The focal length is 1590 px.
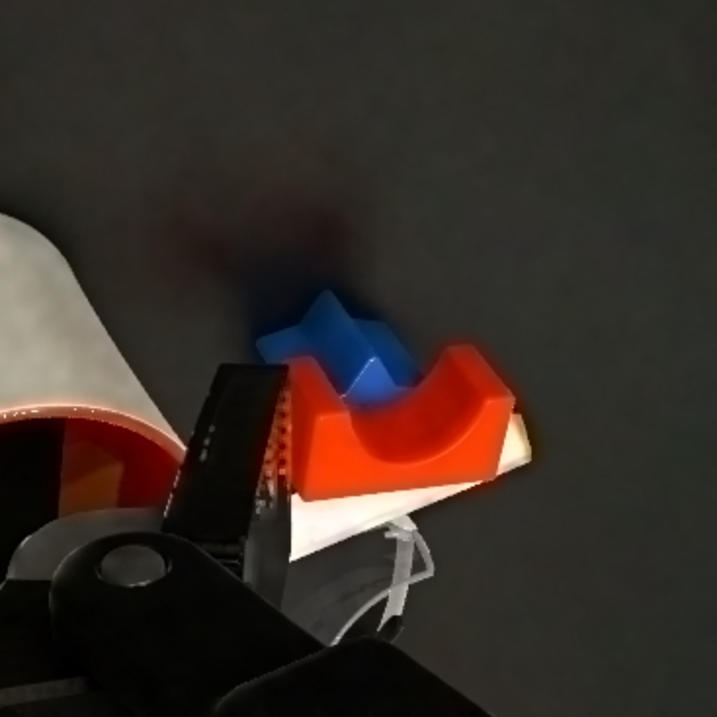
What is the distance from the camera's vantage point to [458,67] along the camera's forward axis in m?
0.46

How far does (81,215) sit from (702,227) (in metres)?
0.21

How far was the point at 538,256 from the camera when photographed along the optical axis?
51.5cm

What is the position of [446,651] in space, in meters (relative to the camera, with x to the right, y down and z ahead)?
(0.033, 0.109, 0.603)

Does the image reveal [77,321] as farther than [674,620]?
No

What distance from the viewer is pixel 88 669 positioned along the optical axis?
0.11 meters

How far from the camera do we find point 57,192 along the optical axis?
43.8 cm

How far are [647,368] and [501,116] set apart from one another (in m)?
0.13

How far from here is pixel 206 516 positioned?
0.425 ft

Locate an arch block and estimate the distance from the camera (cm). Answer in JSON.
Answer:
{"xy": [329, 432], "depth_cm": 42.8}

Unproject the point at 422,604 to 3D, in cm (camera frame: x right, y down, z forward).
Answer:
(2.3, 8.9, 58.4)

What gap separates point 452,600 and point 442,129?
0.19 meters

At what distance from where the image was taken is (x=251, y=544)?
130 mm

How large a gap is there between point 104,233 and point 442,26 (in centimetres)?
11.3

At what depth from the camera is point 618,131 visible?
0.50 meters

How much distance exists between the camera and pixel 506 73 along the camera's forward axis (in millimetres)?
472
